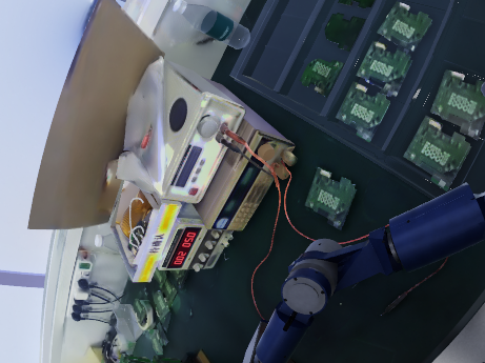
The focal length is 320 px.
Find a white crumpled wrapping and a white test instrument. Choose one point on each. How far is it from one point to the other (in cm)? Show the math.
White crumpled wrapping: at (152, 158), depth ≈ 57.5 cm
White test instrument: at (207, 123), depth ≈ 50.0 cm
Gap in the image plane ≈ 13.1 cm
Depth gap = 57.5 − 50.0 = 7.5 cm
Total distance = √(gap in the image plane² + depth gap²) = √(13.1² + 7.5²) = 15.1 cm
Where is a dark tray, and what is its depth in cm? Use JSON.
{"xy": [464, 6], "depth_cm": 39.3}
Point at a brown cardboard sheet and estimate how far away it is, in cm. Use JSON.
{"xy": [95, 139], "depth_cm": 66.6}
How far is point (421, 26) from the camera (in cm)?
44.0
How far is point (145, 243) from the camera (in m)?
0.57
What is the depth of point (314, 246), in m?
0.36
